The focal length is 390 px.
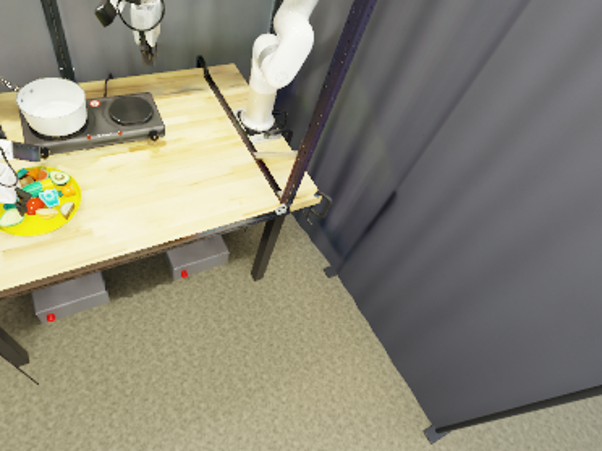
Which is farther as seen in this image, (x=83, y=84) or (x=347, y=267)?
(x=347, y=267)

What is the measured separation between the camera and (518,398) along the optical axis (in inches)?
53.08

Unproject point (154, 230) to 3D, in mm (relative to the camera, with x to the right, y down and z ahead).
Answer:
(-453, 22, 1103)

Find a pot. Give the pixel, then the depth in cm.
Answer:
(52,101), 117.4 cm

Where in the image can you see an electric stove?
(102, 128)

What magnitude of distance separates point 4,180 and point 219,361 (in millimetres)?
1135

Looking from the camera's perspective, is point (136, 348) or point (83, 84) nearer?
point (83, 84)

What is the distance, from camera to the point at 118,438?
139.4 centimetres

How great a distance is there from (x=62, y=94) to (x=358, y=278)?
1.446m

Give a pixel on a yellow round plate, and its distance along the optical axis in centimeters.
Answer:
(44, 227), 101.1 centimeters

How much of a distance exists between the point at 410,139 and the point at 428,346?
32.99 inches

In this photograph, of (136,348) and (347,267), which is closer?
(136,348)

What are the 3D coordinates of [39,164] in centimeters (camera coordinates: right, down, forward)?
(-83.0, -18.3, 112.7)

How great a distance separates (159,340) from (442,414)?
1252 mm

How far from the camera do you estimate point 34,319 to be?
5.073 feet

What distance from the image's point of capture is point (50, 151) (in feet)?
3.687

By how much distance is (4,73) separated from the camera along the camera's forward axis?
1.267m

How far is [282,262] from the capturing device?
2.048 meters

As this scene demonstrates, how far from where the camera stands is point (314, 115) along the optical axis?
0.990m

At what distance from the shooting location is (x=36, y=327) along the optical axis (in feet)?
5.021
